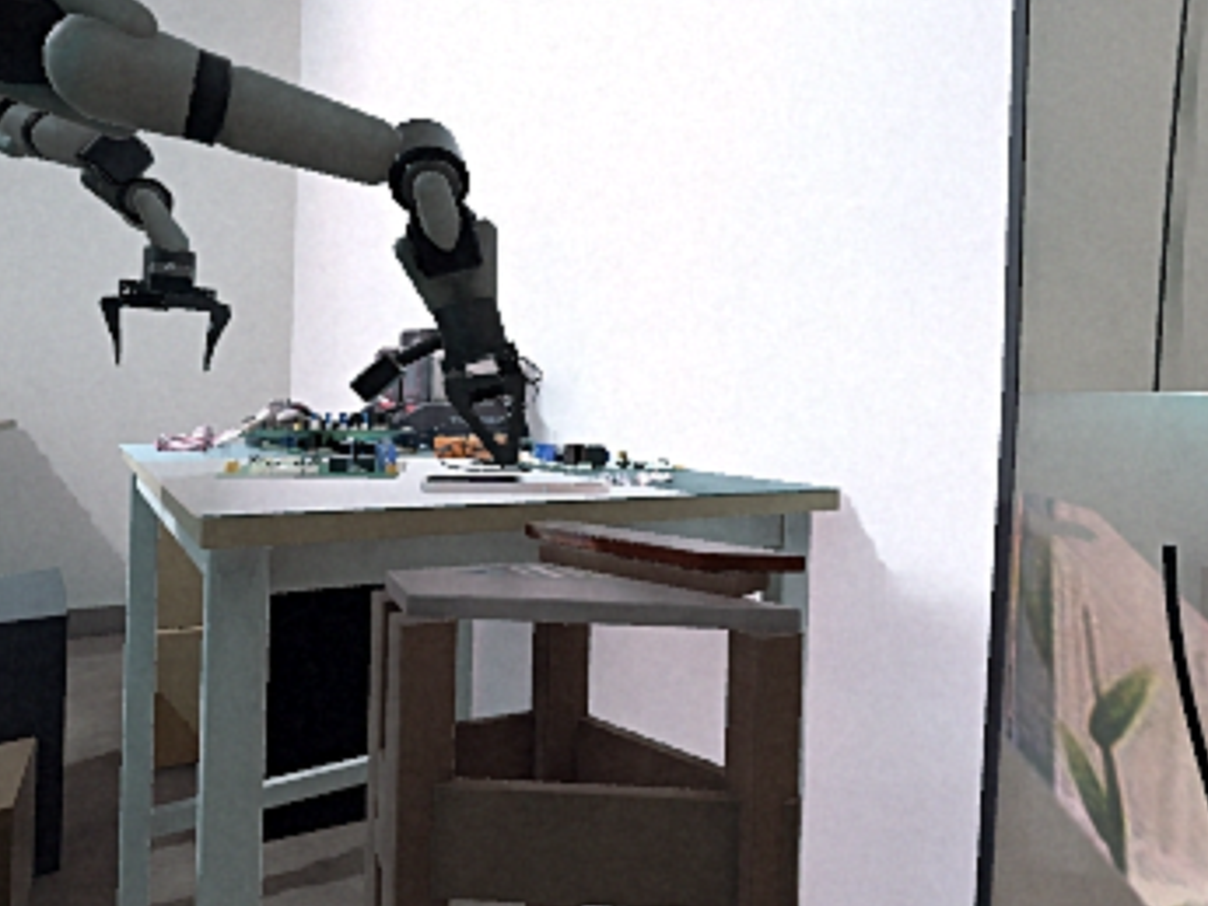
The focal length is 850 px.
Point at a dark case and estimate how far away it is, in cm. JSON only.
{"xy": [1, 655], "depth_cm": 140.2}
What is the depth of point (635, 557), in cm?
59.2
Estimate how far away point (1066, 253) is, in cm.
64.2
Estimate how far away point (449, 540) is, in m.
0.708
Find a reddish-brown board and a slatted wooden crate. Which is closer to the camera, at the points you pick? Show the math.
Reddish-brown board: pixel (600, 536), depth ~ 61.4 cm
Slatted wooden crate: pixel (460, 823), depth ~ 52.1 cm
Comparison: 52.1 < 61.4
Closer: slatted wooden crate
